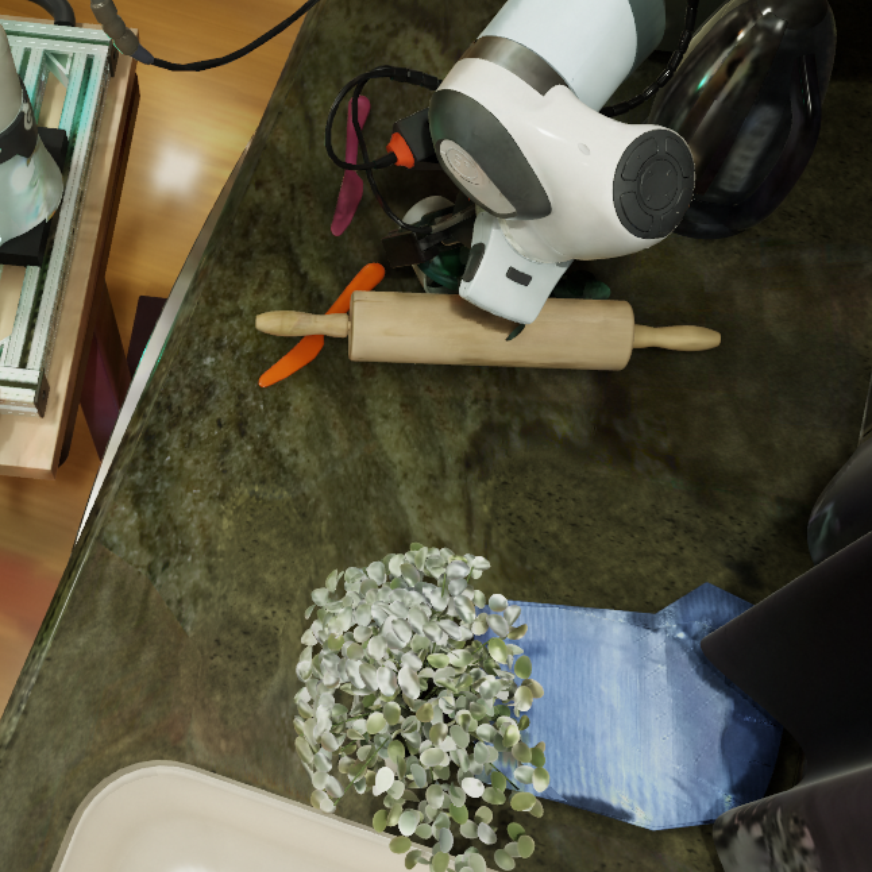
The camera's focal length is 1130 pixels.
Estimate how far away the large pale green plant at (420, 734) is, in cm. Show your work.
Real size ≈ 22.0 cm
Edges: (408, 552), (429, 871)
Apparent size = √((429 − 408)² + (871 − 552)²) = 320 px
Depth = focal length × real size / apparent size = 1130 × 22.0 / 320 = 77.7 cm
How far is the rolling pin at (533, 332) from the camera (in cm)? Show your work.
Real size ≈ 42.5 cm
Edges: (255, 322), (720, 339)
Apparent size = √((720 − 255)² + (339 − 322)²) = 465 px
Depth = focal length × real size / apparent size = 1130 × 42.5 / 465 = 103.3 cm
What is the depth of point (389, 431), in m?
1.036
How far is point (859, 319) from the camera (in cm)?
109.0
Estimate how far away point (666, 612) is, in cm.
97.6
